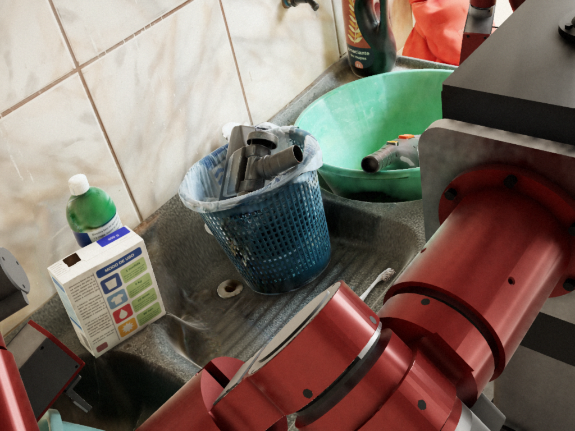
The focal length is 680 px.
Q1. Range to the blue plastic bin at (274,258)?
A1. Roughly 49.4 inches from the viewpoint.

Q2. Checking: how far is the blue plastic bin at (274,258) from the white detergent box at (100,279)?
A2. The distance is about 13.0 inches.

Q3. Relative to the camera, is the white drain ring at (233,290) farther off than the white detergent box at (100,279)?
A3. Yes.

